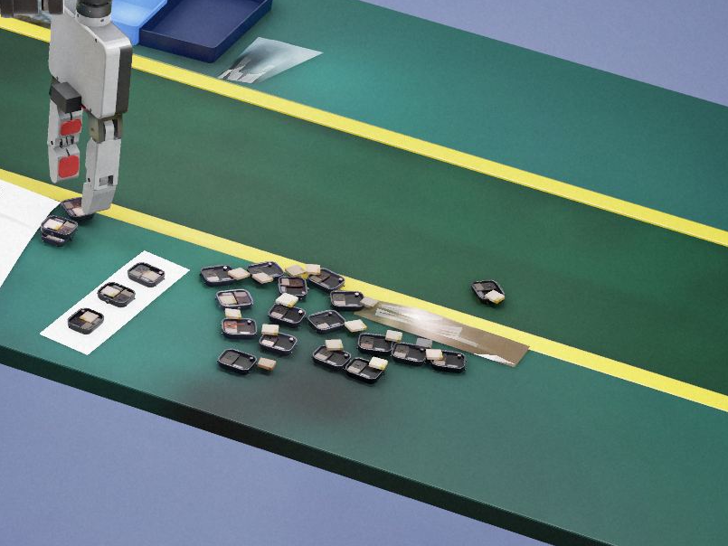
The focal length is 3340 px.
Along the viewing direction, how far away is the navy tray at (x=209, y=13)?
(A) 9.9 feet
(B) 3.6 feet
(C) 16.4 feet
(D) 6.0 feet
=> C
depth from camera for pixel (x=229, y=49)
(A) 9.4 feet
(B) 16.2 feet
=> B
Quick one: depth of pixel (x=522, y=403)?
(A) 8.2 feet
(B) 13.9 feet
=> B
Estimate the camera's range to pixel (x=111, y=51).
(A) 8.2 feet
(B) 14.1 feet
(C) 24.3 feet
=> B
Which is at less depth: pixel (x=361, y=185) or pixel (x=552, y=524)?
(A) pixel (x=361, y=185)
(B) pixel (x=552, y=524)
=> B
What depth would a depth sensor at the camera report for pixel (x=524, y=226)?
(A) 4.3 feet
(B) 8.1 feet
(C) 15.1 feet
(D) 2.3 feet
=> C
